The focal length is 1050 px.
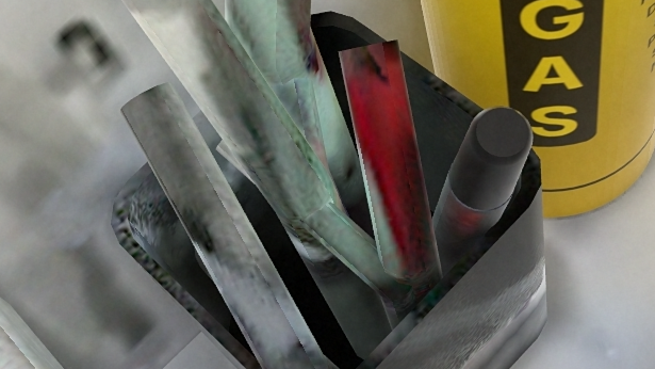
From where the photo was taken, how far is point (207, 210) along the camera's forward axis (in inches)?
8.20

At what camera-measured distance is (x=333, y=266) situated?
244 millimetres

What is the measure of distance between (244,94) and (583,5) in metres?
0.077

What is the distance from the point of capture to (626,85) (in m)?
0.264

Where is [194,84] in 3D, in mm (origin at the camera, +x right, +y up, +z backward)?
(-26, 19, -202)

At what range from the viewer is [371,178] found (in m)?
0.214

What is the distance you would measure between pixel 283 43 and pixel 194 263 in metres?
0.097

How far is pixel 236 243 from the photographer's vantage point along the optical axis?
20.9 centimetres

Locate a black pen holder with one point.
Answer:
(326, 234)

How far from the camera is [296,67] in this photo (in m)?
0.218

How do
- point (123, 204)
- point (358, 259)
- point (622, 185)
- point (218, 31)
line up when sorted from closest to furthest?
point (218, 31)
point (358, 259)
point (123, 204)
point (622, 185)

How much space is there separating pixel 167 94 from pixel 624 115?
0.128 m

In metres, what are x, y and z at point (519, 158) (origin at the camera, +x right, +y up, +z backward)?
(0.034, 0.005, -0.187)

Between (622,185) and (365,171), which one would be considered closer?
(365,171)

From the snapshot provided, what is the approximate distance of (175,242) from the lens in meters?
0.277

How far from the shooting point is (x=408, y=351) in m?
0.229

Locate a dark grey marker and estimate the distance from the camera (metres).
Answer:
[487,163], 0.188 metres

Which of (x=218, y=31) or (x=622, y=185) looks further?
(x=622, y=185)

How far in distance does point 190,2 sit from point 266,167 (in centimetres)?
3.8
